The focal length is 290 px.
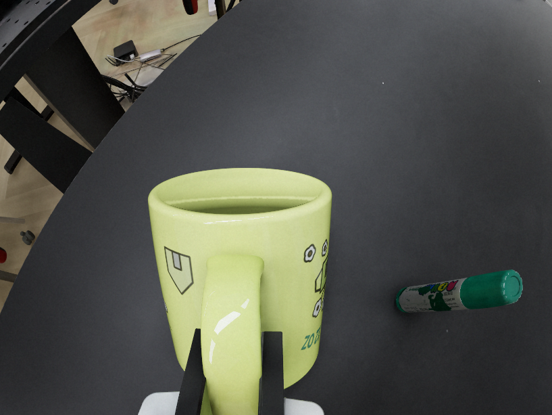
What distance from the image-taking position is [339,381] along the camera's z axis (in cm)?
18.6

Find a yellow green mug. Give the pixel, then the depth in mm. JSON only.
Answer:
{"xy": [226, 272], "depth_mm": 90}

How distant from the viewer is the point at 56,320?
0.194 meters

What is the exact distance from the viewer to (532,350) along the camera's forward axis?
0.599 ft

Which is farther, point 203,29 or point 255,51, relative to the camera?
point 203,29

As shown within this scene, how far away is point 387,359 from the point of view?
0.625 ft

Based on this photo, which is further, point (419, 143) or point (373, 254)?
point (419, 143)

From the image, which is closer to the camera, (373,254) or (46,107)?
(373,254)

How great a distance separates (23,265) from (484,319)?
426 millimetres

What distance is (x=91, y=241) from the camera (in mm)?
218

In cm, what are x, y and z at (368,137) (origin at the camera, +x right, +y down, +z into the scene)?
(8.4, -6.3, 25.0)

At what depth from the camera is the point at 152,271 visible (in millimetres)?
211

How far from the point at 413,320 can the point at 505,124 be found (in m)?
0.255

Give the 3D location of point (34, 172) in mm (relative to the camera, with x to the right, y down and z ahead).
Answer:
(-1162, -154, 1066)

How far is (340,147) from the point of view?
0.246 meters

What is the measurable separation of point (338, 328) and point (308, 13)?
349 mm

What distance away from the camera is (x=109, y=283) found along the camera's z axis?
8.15 inches

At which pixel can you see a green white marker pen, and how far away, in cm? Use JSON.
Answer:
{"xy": [444, 295], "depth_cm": 13.7}

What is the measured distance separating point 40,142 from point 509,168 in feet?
4.053
